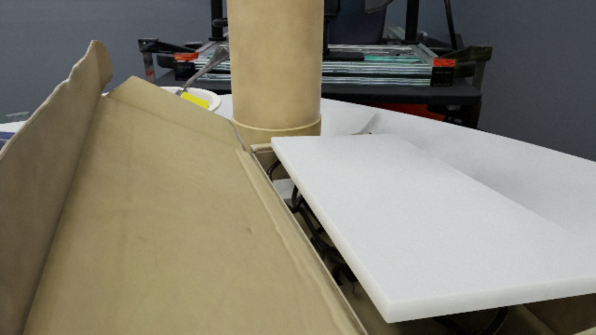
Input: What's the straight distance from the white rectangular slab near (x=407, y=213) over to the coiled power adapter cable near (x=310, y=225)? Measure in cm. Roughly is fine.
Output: roughly 9 centimetres
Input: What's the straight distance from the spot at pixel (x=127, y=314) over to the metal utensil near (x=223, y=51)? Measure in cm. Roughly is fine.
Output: roughly 46 centimetres
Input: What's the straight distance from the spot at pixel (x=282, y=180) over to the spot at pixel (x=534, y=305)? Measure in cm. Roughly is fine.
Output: roughly 22 centimetres
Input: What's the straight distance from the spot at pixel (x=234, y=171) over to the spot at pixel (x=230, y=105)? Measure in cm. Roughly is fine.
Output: roughly 37 centimetres
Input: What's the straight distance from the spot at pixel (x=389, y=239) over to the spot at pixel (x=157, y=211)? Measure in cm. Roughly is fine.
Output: roughly 11 centimetres
